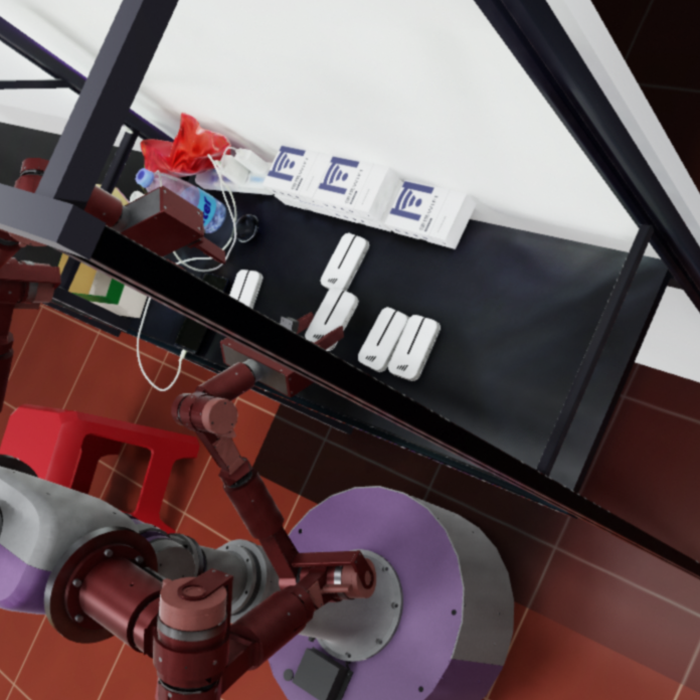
From the lens, point (78,308) is about 6.3 ft away.
Going straight from point (27,582) to point (500,689) covers 4.1 ft.
In the comparison between point (299,501) and point (566,674), the closer to the camera is point (566,674).
The depth offset of point (573,663) relative to point (245,598) is 1.1 ft.
